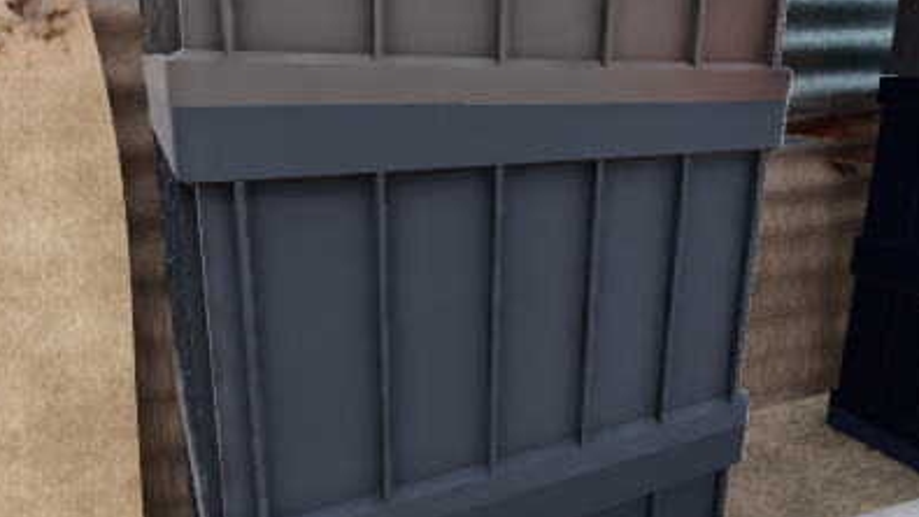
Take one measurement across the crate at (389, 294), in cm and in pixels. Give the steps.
True size ≈ 27.6 cm
Edge pixels: (457, 511), (467, 104)
Size in pixels = √((467 - 457)² + (511 - 104)²) = 407 px
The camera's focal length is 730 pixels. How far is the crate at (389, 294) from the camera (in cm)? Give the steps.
Distance = focal length × true size / size in pixels = 730 × 27.6 / 407 = 49.5 cm
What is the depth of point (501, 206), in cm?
46.3
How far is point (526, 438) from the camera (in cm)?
53.3
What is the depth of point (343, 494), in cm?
46.9
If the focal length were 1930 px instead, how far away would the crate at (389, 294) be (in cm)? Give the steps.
Distance = focal length × true size / size in pixels = 1930 × 27.6 / 407 = 130.9 cm
